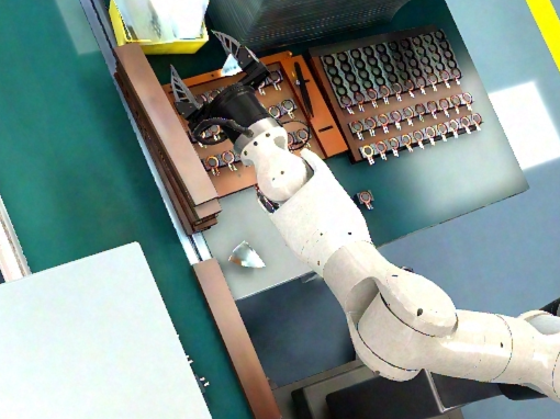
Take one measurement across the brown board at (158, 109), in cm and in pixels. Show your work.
Actual size: about 30.5 cm
Endpoints: (124, 45), (206, 201)
Size in pixels = sqrt((206 - 124)^2 + (201 - 45)^2) = 176 px
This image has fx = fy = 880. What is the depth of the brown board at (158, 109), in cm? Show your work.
Depth = focal length * actual size / size in pixels = 880 * 30.5 / 176 = 152.5 cm
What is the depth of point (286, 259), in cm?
162.5
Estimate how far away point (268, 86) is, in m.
1.694
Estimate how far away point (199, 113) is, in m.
1.317
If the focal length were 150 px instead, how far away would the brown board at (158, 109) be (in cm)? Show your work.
Depth = focal length * actual size / size in pixels = 150 * 30.5 / 176 = 26.0 cm
